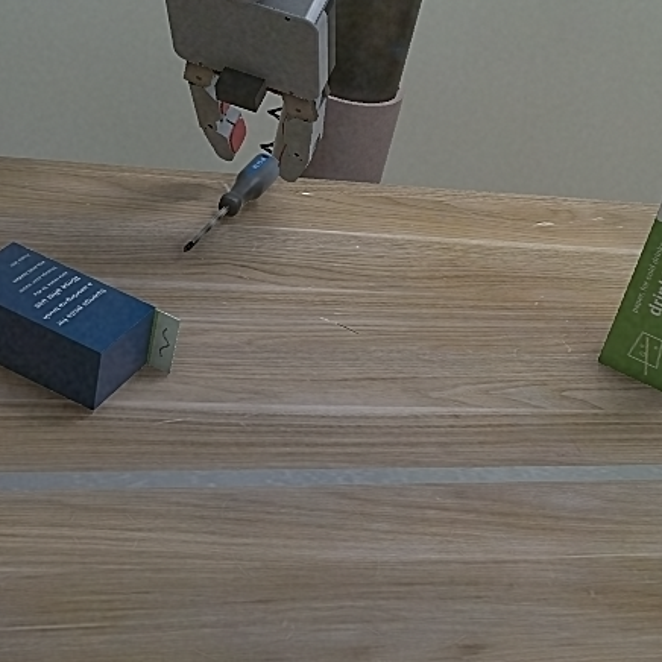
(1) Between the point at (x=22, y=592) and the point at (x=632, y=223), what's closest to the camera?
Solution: The point at (x=22, y=592)
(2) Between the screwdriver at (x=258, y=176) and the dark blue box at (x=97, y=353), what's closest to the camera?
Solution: The dark blue box
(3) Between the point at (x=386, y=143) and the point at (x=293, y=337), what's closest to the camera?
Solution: The point at (x=293, y=337)
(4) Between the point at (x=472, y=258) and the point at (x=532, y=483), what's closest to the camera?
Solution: The point at (x=532, y=483)
